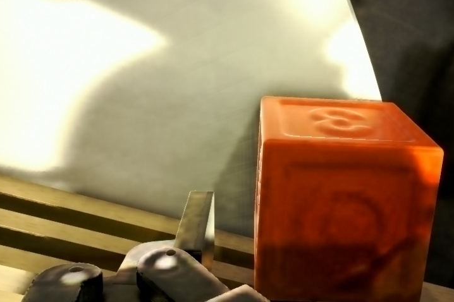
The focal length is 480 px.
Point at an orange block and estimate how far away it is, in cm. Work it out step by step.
Pixel: (354, 239)
Opposite edges: (255, 197), (435, 206)
Span in the image = sqrt((435 - 255)^2 + (206 - 197)^2) = 180 px
Actual span: about 5.4 cm
Distance = focal length * actual span / span in the image = 480 * 5.4 / 180 = 14.4 cm
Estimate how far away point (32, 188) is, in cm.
19.1
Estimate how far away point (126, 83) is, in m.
0.186
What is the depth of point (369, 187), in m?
0.142
